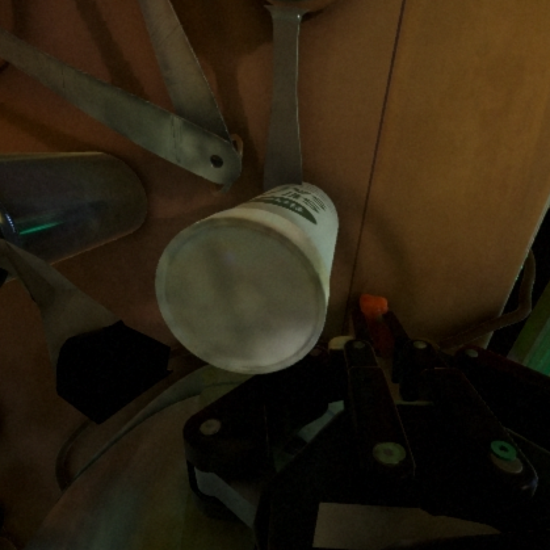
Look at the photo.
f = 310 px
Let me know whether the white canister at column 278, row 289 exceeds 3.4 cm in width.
yes

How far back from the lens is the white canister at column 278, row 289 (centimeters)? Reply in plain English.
The depth of the white canister at column 278, row 289 is 7.1 cm.

